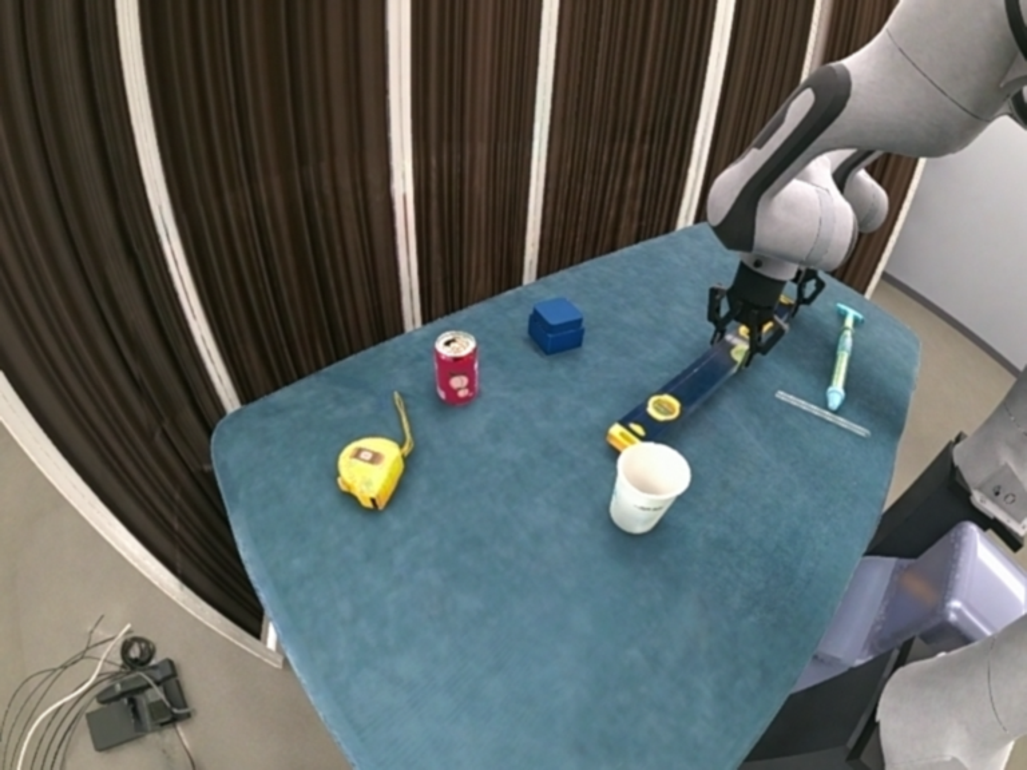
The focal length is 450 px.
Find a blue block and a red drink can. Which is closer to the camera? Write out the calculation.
Blue block: pixel (559, 318), depth ≈ 63.6 cm
Red drink can: pixel (453, 377), depth ≈ 54.1 cm
Comparison: 54.1 < 63.6
Answer: red drink can
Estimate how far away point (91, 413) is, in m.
0.417
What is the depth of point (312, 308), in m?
0.872
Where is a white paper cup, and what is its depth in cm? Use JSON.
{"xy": [662, 476], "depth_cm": 45.6}
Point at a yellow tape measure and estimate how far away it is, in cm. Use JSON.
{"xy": [359, 460], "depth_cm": 46.0}
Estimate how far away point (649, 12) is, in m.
0.876
